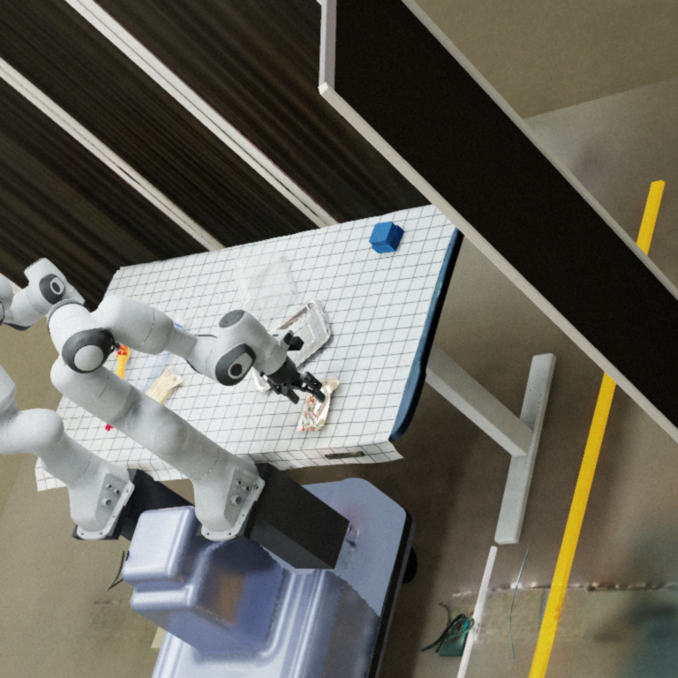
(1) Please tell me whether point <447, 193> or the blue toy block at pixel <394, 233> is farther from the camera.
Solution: the blue toy block at pixel <394, 233>
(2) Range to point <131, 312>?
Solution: about 3.75 m
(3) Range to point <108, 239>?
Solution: about 5.38 m
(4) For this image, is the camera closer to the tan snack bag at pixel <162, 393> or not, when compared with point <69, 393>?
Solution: no
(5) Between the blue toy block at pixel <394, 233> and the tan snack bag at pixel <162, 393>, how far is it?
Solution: about 0.82 m
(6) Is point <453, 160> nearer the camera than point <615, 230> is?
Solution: yes
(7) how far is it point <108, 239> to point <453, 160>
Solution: about 2.25 m
